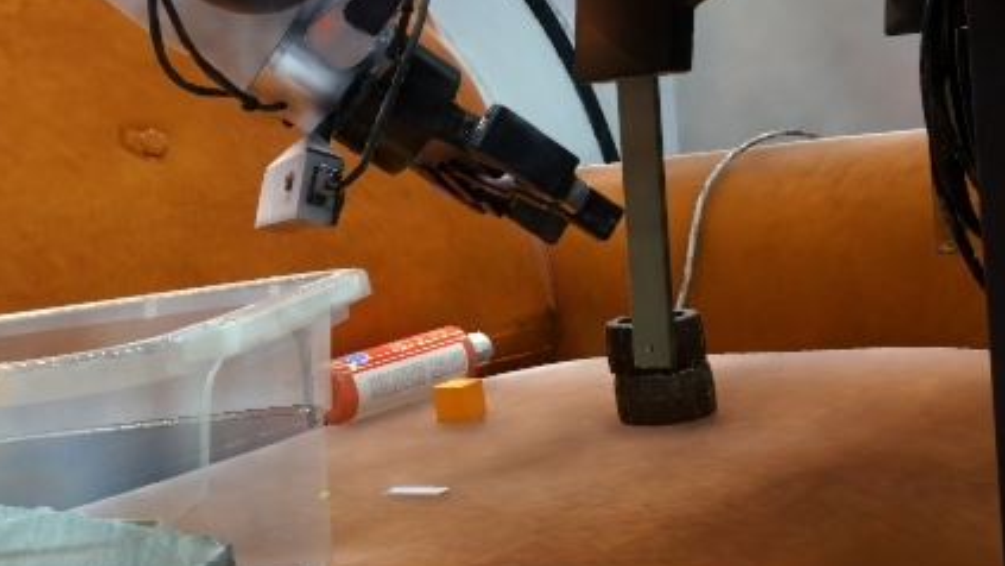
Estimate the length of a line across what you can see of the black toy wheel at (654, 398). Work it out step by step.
Actual size ≈ 5.8 cm
Endpoints: (618, 405), (714, 389)
Apparent size = √((714 - 618)² + (405 - 389)²) = 97 px
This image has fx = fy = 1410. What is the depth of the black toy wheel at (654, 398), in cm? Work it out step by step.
Depth = focal length × actual size / apparent size = 1410 × 5.8 / 97 = 84.3 cm
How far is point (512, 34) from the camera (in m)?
1.685
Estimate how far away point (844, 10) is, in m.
1.273
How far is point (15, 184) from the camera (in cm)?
97.8
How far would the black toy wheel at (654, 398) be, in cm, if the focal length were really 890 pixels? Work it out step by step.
Depth = focal length × actual size / apparent size = 890 × 5.8 / 97 = 53.2 cm
